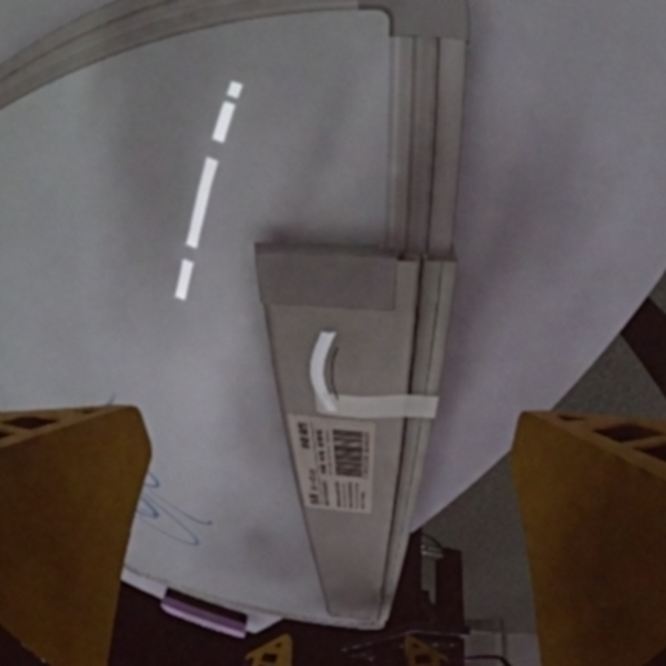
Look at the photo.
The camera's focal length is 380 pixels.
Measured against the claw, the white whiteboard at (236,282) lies left.
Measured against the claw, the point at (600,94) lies right.
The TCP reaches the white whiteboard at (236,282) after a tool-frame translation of 2.8 cm left, 2.3 cm up and 3.9 cm forward.
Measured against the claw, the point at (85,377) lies left.
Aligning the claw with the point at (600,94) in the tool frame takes 7.2 cm right and 8.0 cm up.
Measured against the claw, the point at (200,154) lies left.
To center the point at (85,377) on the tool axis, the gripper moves 11.6 cm left and 2.2 cm down.
